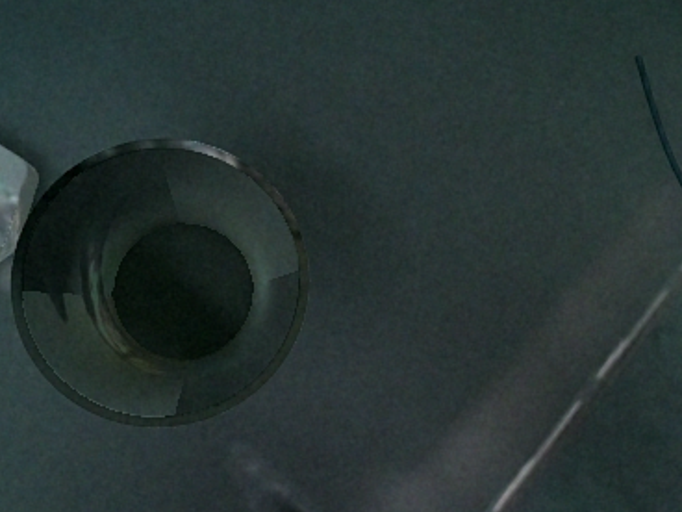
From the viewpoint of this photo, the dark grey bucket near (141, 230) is 62.2 centimeters away.
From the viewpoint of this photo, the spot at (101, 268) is 58.1 centimeters away.
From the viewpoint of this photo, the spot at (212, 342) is 64.0 centimeters away.
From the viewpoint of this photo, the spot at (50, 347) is 43.1 centimeters away.
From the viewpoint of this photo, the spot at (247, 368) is 47.9 centimeters away.
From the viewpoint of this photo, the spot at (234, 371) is 49.9 centimeters away.
